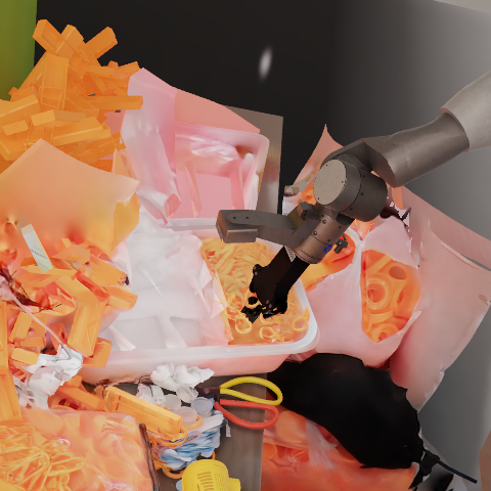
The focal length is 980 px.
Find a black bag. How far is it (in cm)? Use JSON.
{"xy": [382, 420], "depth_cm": 156.4}
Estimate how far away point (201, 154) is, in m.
1.782
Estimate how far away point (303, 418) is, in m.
1.570
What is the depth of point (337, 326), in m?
1.646
